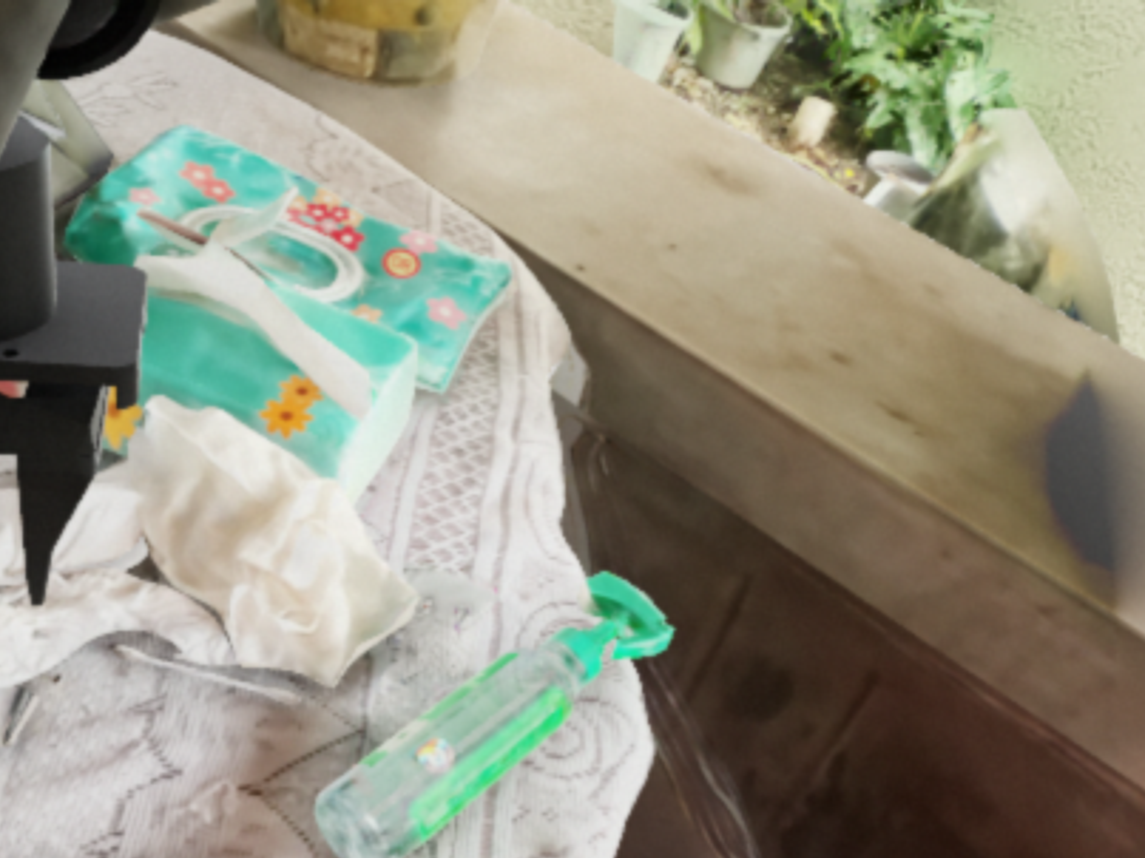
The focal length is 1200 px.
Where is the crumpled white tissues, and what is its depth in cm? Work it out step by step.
Location: (271, 546)
Edges: (145, 404), (359, 656)
Size in pixels = √((359 − 145)² + (656 − 404)²) = 331 px
Real size ≈ 13.4 cm
Distance = focal length × real size ÷ size in pixels = 1200 × 13.4 ÷ 331 = 48.6 cm
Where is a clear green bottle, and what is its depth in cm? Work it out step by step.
Location: (504, 725)
Edges: (332, 849), (565, 663)
Size in pixels = √((565 − 332)² + (849 − 663)²) = 298 px
Real size ≈ 11.0 cm
Distance = focal length × real size ÷ size in pixels = 1200 × 11.0 ÷ 298 = 44.3 cm
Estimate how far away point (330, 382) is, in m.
0.496
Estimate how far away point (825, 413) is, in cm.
72.3
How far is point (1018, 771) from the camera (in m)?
0.842
